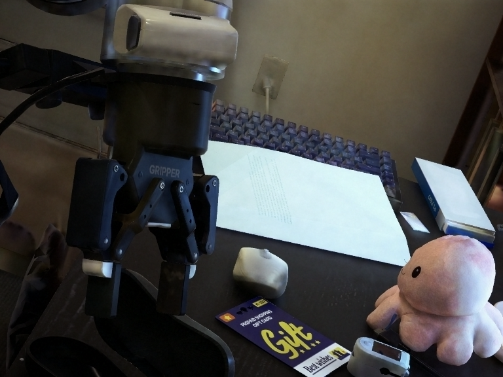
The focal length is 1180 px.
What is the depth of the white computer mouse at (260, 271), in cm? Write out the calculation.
Real size: about 6.3 cm
Opposite edges: (235, 263), (287, 281)
Apparent size = sqrt((287 - 235)^2 + (281 - 263)^2) = 55 px
Depth = focal length * real size / apparent size = 1180 * 6.3 / 55 = 135.2 cm
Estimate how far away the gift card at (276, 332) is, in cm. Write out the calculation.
Real size: about 13.4 cm
Opposite edges: (234, 307), (336, 369)
Apparent size = sqrt((336 - 234)^2 + (369 - 307)^2) = 119 px
Depth = focal length * real size / apparent size = 1180 * 13.4 / 119 = 132.9 cm
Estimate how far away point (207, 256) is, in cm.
139.2
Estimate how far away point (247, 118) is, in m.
1.741
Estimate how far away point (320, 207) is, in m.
1.584
